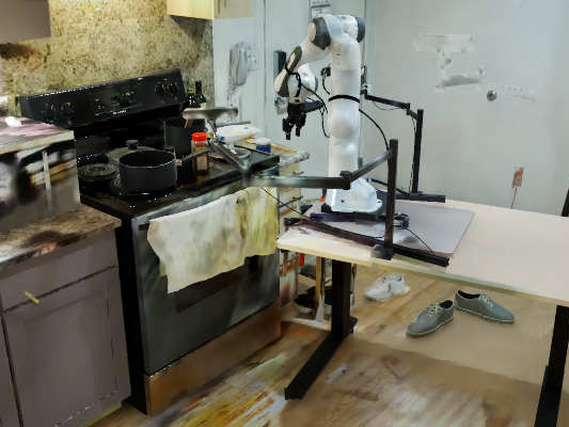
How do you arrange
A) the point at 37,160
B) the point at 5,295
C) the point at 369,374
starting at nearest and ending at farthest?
1. the point at 5,295
2. the point at 37,160
3. the point at 369,374

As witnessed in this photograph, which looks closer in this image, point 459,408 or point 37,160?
point 37,160

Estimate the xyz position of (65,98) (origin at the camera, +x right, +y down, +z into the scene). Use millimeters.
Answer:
(-854, -448, 2610)

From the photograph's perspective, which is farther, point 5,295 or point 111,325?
point 111,325

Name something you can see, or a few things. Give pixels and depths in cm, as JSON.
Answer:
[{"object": "light towel", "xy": [203, 237], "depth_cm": 245.6}, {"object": "grey shoe", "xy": [426, 328], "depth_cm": 314.6}, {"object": "black saucepan", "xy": [136, 171], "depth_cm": 232.7}]

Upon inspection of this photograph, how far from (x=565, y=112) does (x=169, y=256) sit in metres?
2.452

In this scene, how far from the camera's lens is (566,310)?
249.4cm

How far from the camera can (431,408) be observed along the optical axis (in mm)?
2686

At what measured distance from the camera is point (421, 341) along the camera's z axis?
10.275 feet

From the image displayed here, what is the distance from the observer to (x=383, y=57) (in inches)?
169.83

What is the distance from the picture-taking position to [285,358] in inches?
118.32

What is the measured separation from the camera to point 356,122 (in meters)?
2.419

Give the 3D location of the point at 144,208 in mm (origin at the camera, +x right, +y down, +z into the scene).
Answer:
(-479, -16, 2291)

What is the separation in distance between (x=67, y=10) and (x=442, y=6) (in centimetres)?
227.6

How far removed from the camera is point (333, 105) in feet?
7.935

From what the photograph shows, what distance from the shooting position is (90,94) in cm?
269.3

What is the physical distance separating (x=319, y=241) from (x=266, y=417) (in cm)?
75.8

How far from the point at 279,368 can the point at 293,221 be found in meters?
0.769
